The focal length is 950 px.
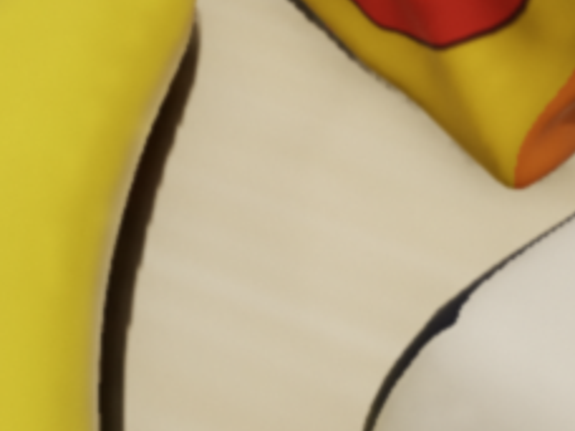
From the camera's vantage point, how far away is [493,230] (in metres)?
0.155

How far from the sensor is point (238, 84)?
0.168m

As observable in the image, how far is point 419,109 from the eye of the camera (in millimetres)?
171

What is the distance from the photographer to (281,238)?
0.147 meters

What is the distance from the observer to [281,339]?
0.136m

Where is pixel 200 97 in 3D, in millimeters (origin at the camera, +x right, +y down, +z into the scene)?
(-15, -21, 164)

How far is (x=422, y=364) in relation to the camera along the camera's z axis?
0.165ft

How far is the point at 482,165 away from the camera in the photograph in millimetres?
162

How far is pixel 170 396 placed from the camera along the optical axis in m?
0.127

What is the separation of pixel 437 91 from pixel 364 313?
4.4cm

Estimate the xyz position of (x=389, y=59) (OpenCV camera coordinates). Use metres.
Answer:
(0.018, -0.028, 0.169)

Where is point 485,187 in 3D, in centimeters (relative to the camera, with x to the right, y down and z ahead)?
(3.3, -0.5, 16.1)

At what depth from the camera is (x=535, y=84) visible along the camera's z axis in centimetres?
14.7

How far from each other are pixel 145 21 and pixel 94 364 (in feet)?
0.187
